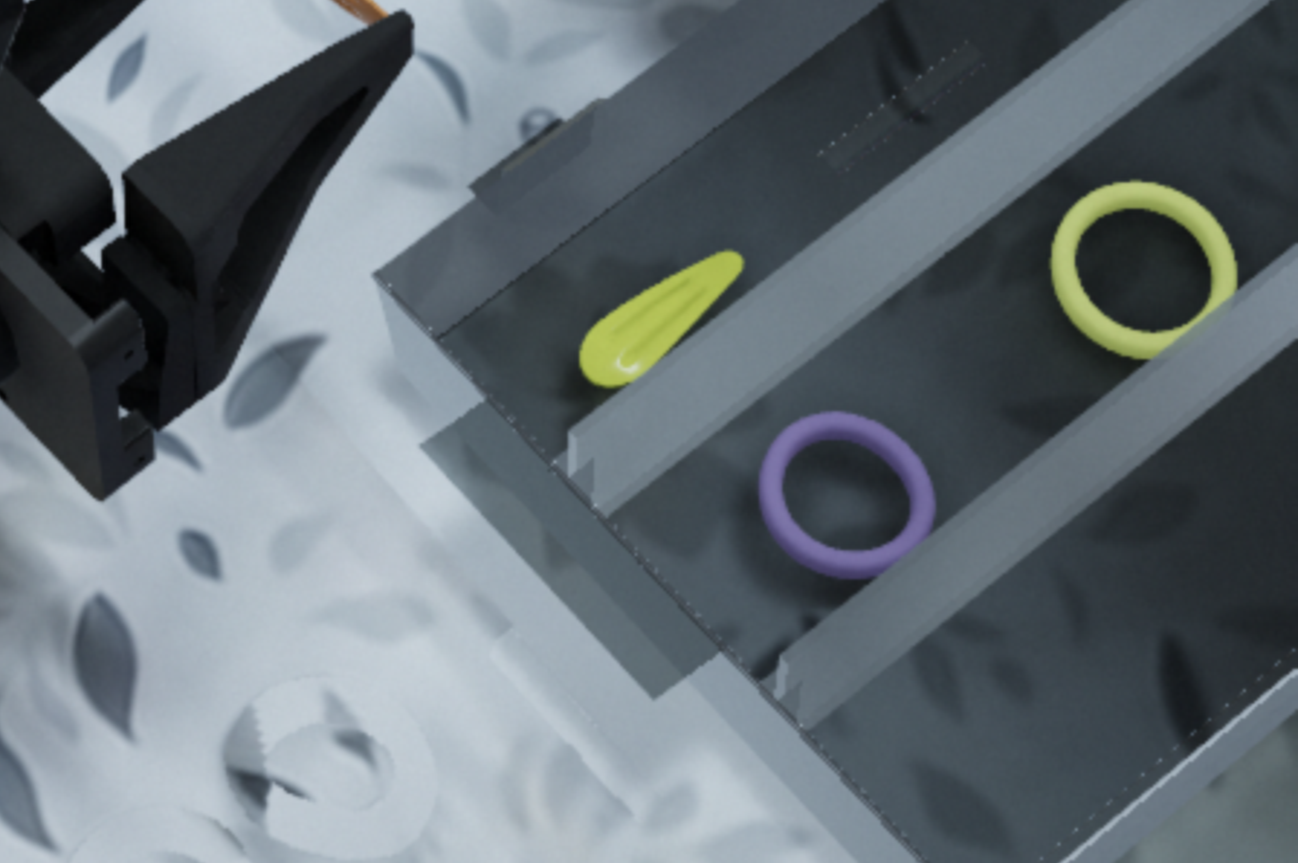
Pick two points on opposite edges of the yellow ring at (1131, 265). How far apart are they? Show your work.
True size ~ 4.1 cm
Opposite edges: (1069, 316), (1204, 208)
Apparent size = sqrt((1204 - 1069)**2 + (316 - 208)**2) = 173 px
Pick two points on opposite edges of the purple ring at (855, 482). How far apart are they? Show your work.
True size ~ 3.7 cm
Opposite edges: (786, 552), (901, 438)
Apparent size = sqrt((901 - 786)**2 + (552 - 438)**2) = 162 px
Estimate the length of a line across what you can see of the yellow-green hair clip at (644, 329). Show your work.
True size ~ 4.6 cm
Opposite edges: (585, 374), (741, 257)
Apparent size = sqrt((741 - 585)**2 + (374 - 257)**2) = 195 px
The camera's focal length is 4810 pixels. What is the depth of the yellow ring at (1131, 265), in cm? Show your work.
Depth = focal length * true size / apparent size = 4810 * 4.1 / 173 = 114.0 cm
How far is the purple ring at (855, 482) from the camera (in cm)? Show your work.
Depth = focal length * true size / apparent size = 4810 * 3.7 / 162 = 109.9 cm
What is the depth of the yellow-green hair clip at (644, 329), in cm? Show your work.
Depth = focal length * true size / apparent size = 4810 * 4.6 / 195 = 113.5 cm
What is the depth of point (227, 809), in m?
1.047
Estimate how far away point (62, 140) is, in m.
0.883
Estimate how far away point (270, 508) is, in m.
1.080
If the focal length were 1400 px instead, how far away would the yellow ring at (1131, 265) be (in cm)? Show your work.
Depth = focal length * true size / apparent size = 1400 * 4.1 / 173 = 33.2 cm
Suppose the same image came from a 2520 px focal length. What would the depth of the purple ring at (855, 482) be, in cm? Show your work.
Depth = focal length * true size / apparent size = 2520 * 3.7 / 162 = 57.6 cm
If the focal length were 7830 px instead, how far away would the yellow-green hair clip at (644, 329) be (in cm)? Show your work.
Depth = focal length * true size / apparent size = 7830 * 4.6 / 195 = 184.7 cm
